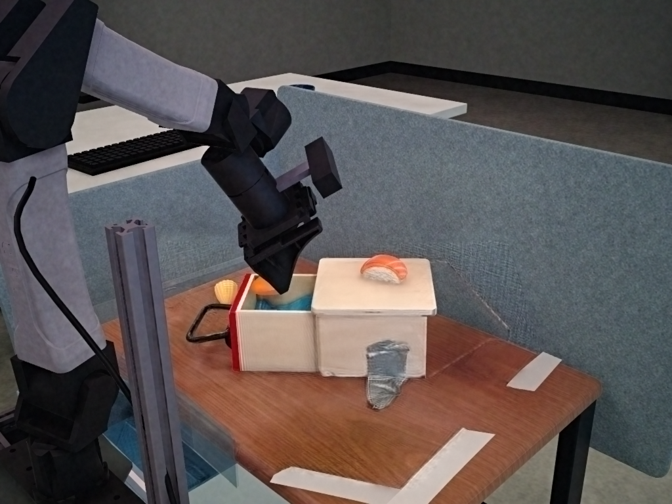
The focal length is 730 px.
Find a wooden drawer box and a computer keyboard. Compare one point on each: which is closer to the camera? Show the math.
Wooden drawer box: pixel (370, 312), depth ≈ 85.8 cm
Computer keyboard: pixel (159, 143), depth ≈ 164.2 cm
Depths: 85.8 < 164.2
Closer: wooden drawer box
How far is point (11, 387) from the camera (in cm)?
206.2
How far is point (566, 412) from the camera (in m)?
0.84
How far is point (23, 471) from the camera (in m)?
0.72
